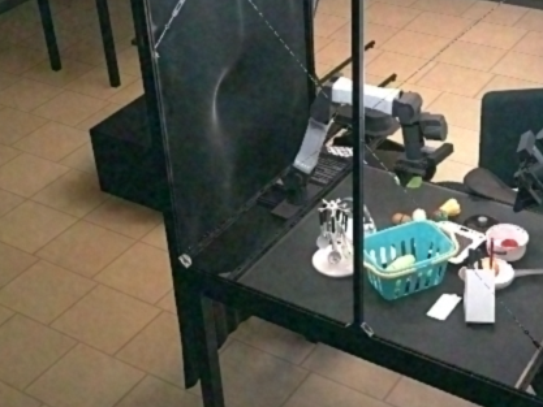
Is the teal basket at pixel (426,234) at less than 5 ft from the camera? Answer: no
How far do you reckon the white knife block at pixel (479,312) is from the teal basket at pixel (426,234)? (in feet) Roughly is fine. Just the number. Answer: 1
need distance the point at (517,246) to the point at (263,332)
(in feet) Roughly is fine. Just the number. Answer: 4
Am I right that the point at (52,338) is closer to the camera than the point at (432,304), or not? Answer: no
Give the range difference of the point at (263,332) relative to the point at (478,334). (in feet) Roughly is fine. Just the number. Answer: 4
Who's farther from the camera here, the point at (335,377) or the point at (517,246)? Answer: point at (335,377)
